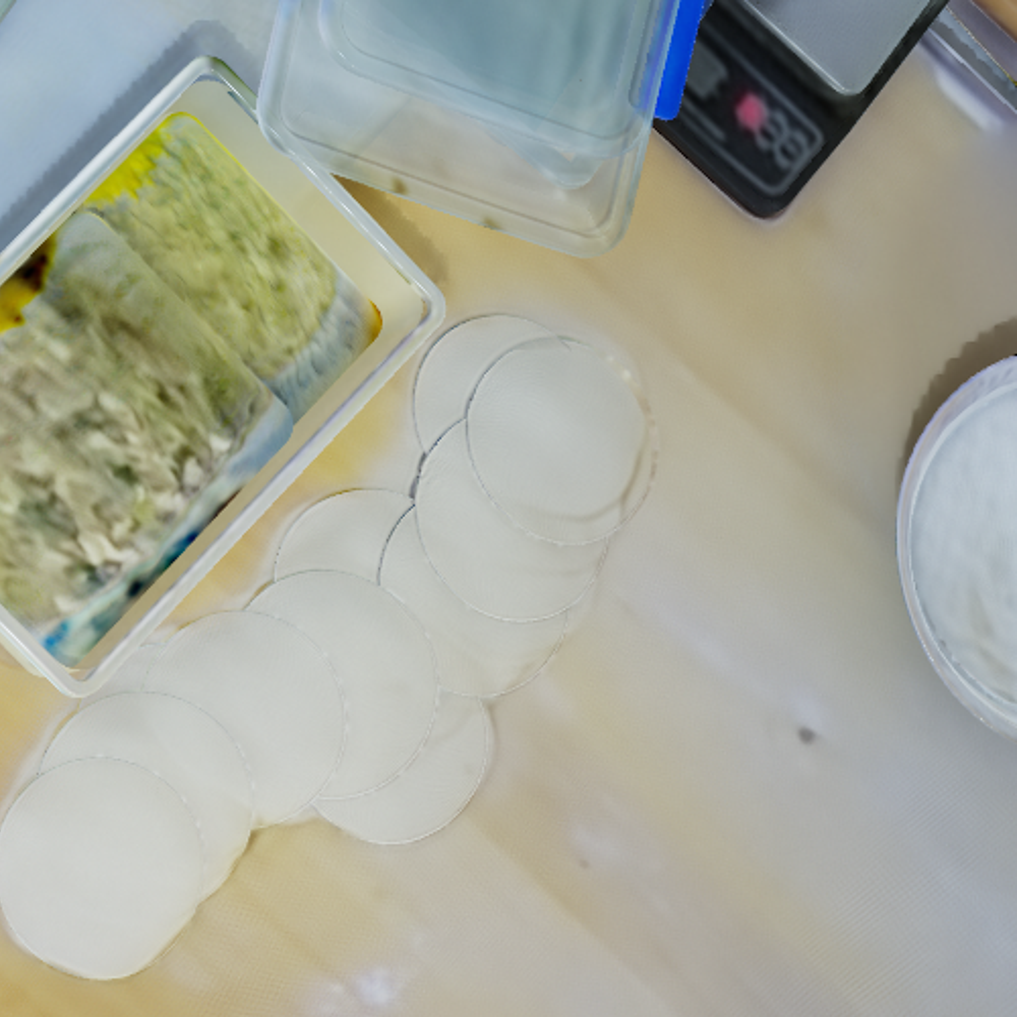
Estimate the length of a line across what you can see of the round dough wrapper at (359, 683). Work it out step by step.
Real size ≈ 11.5 cm
Edge pixels: (315, 569), (396, 776)
Size in pixels = √((396 − 315)² + (776 − 569)²) = 222 px
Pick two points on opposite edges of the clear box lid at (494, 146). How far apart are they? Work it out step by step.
Real size ≈ 21.0 cm
Edge pixels: (264, 65), (636, 196)
Size in pixels = √((636 − 264)² + (196 − 65)²) = 394 px
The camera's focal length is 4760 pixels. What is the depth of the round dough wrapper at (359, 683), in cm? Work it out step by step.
Depth = focal length × real size / size in pixels = 4760 × 11.5 / 222 = 246.6 cm
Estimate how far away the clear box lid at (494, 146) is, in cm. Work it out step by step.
Depth = focal length × real size / size in pixels = 4760 × 21.0 / 394 = 253.7 cm
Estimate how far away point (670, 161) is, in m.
2.562
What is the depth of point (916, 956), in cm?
254.4
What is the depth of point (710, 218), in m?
2.566
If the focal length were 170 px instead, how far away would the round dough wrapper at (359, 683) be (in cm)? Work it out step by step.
Depth = focal length × real size / size in pixels = 170 × 11.5 / 222 = 8.8 cm
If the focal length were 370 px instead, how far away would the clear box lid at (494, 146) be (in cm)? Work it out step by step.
Depth = focal length × real size / size in pixels = 370 × 21.0 / 394 = 19.7 cm
